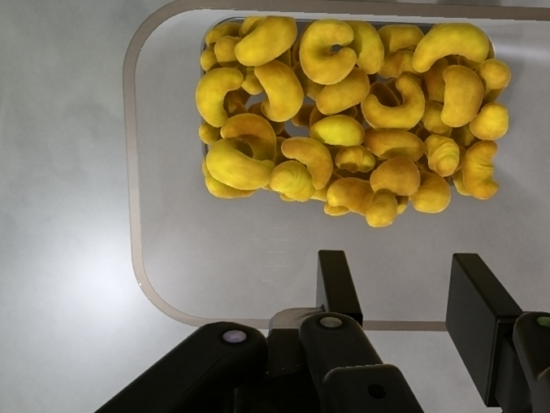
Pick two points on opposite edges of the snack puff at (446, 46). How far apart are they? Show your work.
Real span ≈ 3.4 cm
Edges: (416, 48), (488, 44)
Span in pixels = sqrt((488 - 416)^2 + (48 - 44)^2) = 72 px
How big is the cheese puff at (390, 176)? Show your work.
Real span ≈ 2.3 cm
Edges: (370, 176), (420, 176)
Span in pixels = 420 - 370 = 50 px
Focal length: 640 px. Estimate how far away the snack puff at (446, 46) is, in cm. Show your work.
Distance = focal length * real span / span in pixels = 640 * 3.4 / 72 = 30.2 cm
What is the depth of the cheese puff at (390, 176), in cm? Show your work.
Distance = focal length * real span / span in pixels = 640 * 2.3 / 50 = 29.4 cm
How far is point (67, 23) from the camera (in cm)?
32.1
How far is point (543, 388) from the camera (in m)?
0.102
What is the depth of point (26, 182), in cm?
34.4
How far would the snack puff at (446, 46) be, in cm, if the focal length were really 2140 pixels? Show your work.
Distance = focal length * real span / span in pixels = 2140 * 3.4 / 72 = 101.1 cm
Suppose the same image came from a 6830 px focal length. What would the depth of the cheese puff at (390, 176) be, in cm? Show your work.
Distance = focal length * real span / span in pixels = 6830 * 2.3 / 50 = 314.2 cm
